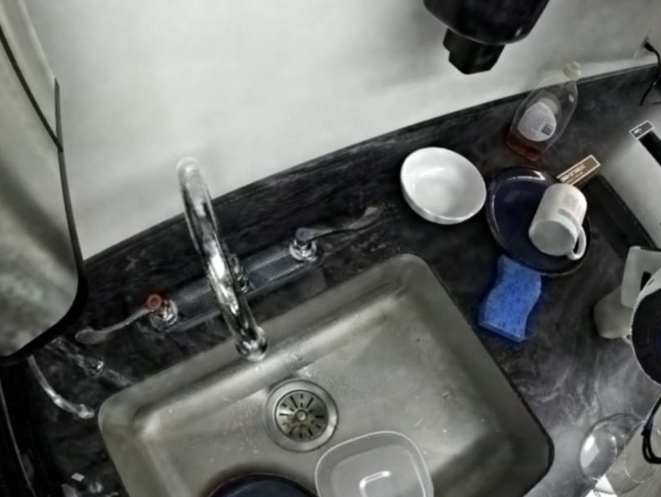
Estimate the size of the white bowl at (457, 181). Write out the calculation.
Physical size ~ 13.9 cm
Edges: (410, 154), (472, 216)
Size in pixels = sqrt((472 - 410)**2 + (216 - 154)**2) = 88 px
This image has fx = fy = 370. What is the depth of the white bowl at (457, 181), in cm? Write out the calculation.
Distance from the camera = focal length * physical size / size in pixels = 370 * 13.9 / 88 = 58.4 cm
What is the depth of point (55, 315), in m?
0.11
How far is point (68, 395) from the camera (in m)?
0.34
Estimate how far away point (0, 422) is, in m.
0.24
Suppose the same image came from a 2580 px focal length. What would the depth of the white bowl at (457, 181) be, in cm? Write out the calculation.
Distance from the camera = focal length * physical size / size in pixels = 2580 * 13.9 / 88 = 407.5 cm
